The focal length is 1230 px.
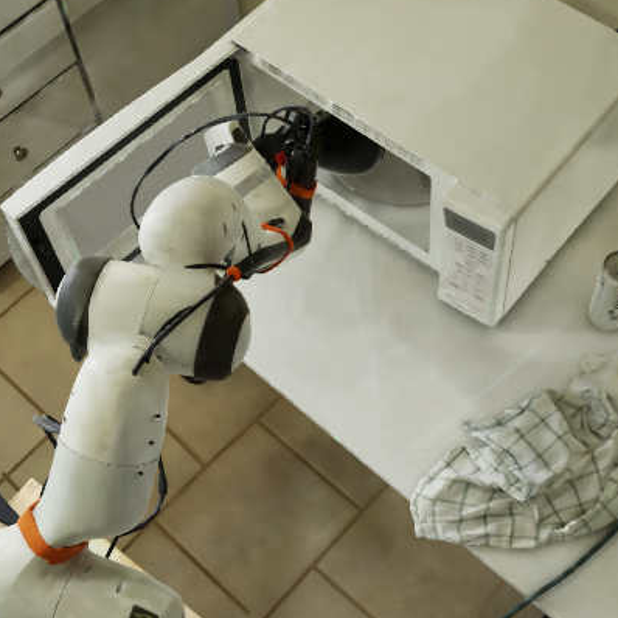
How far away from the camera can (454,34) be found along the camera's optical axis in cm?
181.5

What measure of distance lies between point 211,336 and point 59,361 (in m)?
1.555

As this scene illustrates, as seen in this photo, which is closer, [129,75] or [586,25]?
[586,25]

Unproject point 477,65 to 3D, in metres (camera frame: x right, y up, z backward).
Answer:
(0.246, 0.355, -1.785)

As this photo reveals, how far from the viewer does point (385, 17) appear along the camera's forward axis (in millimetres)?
1839

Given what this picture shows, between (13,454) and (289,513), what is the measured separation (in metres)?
0.625

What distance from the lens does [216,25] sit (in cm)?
285.5

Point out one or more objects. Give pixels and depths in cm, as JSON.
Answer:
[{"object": "white microwave", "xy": [398, 31], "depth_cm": 182.5}, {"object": "white checked towel", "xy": [552, 472], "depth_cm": 175.5}, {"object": "white drink can", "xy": [606, 306], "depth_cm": 184.7}]

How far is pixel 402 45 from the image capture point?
1.812 m

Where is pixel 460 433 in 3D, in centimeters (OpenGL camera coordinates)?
(22.8, -18.8, -184.8)

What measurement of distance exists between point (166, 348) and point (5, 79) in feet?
4.296

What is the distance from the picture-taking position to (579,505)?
5.775 feet

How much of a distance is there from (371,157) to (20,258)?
22.32 inches

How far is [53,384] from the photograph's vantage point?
2767 millimetres

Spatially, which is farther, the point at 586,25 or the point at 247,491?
the point at 247,491

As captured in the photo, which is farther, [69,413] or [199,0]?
[199,0]

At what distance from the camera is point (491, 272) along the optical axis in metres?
1.768

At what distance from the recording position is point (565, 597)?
1724mm
